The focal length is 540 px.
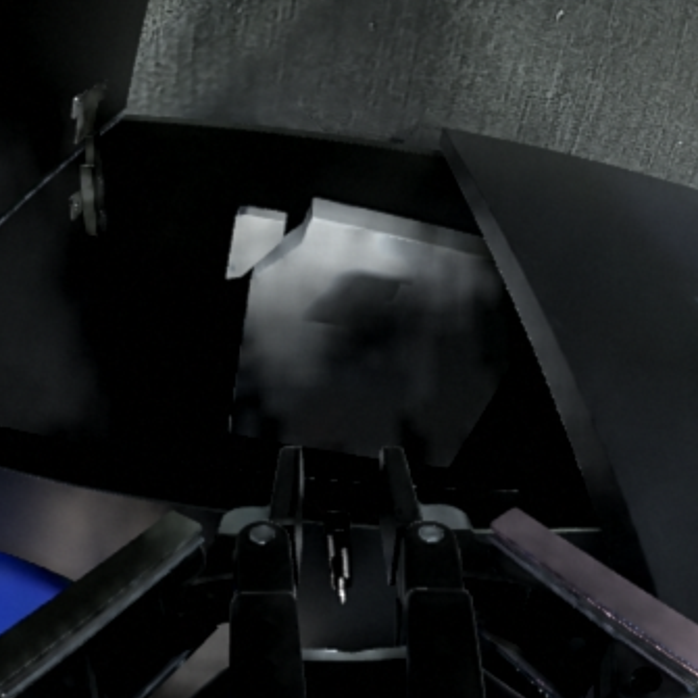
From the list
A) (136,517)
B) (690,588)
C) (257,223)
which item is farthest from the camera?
(257,223)

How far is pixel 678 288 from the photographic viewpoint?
28.6 centimetres

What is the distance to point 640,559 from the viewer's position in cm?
14.4

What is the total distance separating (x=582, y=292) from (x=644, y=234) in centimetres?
13.5

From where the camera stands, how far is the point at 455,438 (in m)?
0.63

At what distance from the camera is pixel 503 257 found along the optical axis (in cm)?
29.4

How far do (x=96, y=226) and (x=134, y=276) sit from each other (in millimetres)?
144

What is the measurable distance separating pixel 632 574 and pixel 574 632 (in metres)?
0.07

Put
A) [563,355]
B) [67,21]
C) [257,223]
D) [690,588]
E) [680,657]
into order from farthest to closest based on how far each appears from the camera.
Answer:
[257,223] > [67,21] > [563,355] > [690,588] > [680,657]

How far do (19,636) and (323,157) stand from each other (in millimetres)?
441

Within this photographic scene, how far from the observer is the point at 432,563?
107 millimetres

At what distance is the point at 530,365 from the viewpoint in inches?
24.22

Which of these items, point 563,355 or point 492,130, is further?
point 492,130

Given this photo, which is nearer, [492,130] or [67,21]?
[67,21]

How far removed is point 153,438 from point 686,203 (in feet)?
2.25

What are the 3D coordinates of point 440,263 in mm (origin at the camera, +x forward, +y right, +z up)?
(476, 82, 75)

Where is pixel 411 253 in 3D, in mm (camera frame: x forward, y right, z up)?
(468, 55, 83)

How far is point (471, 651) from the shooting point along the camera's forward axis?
8.1cm

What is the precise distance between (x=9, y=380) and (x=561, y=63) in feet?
1.94

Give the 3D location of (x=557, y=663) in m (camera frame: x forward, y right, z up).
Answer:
(0.098, 0.045, -0.068)

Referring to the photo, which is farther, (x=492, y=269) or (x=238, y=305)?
(x=238, y=305)

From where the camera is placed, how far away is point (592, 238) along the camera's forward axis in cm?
31.7

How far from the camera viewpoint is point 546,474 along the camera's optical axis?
75.4cm
